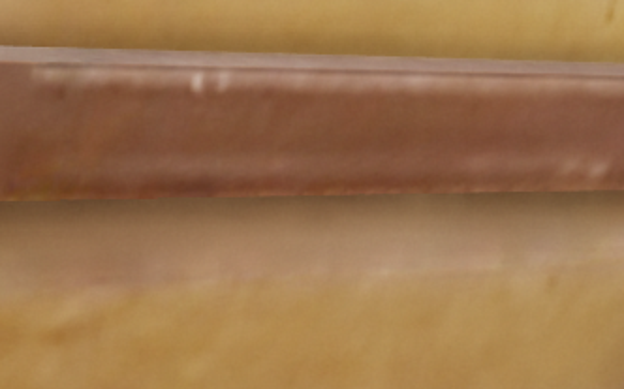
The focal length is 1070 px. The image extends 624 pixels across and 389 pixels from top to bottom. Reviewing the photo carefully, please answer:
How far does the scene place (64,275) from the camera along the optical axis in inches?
7.47

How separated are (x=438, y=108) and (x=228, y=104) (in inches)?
1.55

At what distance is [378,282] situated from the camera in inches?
8.51

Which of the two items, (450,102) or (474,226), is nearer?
(450,102)

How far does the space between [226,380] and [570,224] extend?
0.078 m

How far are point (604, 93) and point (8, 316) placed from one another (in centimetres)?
11.6

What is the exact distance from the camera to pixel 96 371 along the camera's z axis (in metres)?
0.201

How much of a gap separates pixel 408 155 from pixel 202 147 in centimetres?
3.9

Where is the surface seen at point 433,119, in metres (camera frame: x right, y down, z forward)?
(0.021, -0.013, 0.190)

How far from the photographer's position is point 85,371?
0.656 feet

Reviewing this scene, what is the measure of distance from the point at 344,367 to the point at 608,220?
0.063 metres

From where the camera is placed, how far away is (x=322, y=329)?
0.709 ft

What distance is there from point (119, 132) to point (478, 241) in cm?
8.5

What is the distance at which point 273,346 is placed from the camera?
0.214 metres

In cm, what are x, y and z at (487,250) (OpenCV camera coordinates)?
(3.6, 1.1, 22.3)

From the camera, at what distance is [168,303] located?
200mm

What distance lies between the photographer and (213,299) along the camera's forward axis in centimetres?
20.4

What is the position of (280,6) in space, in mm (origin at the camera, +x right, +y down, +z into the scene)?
(-5, -32, 183)

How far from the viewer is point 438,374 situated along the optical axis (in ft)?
0.763
